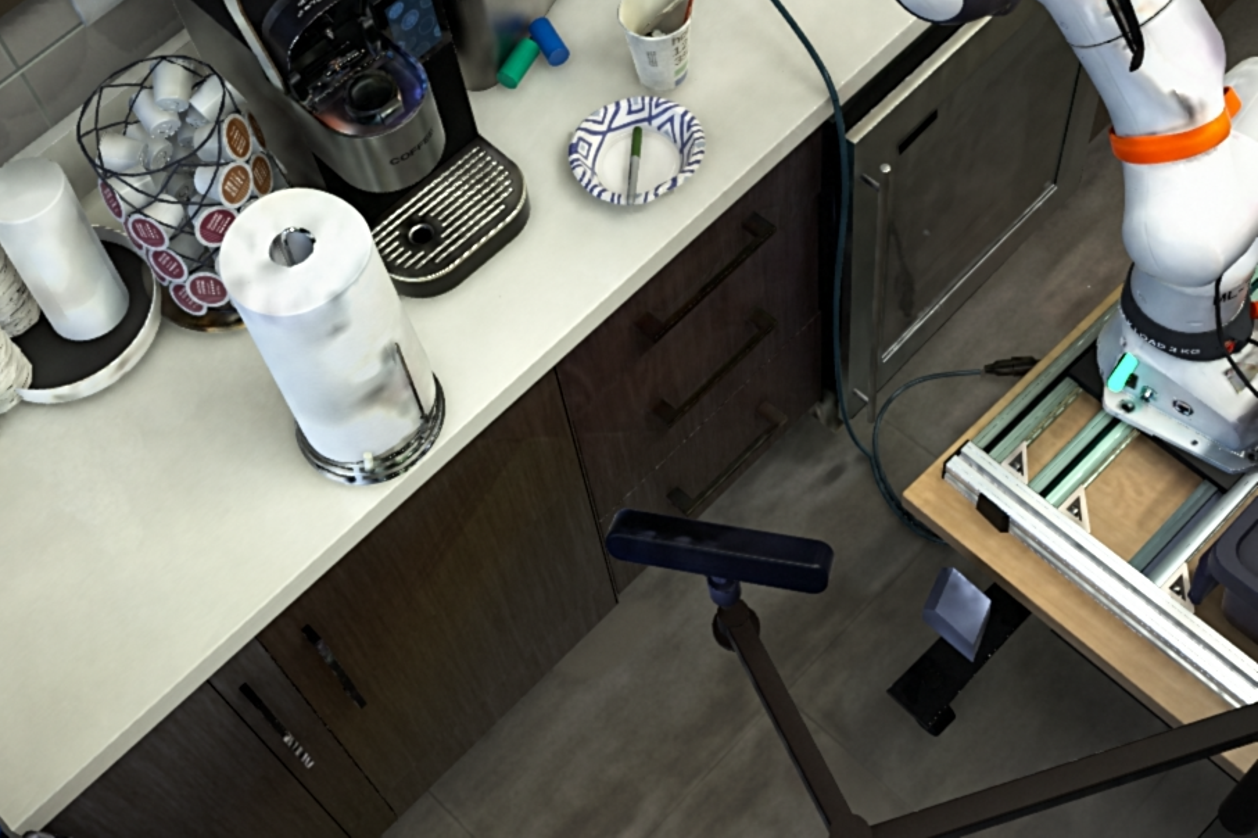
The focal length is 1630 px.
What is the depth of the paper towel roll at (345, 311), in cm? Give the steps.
True size ≈ 14.2 cm
Edges: (263, 357), (393, 286)
Apparent size = √((393 - 263)² + (357 - 286)²) = 148 px
Distance from the camera = focal length × true size / apparent size = 1630 × 14.2 / 148 = 156.4 cm
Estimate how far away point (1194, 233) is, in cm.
142.5
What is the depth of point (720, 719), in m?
2.434
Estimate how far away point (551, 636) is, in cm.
233.2
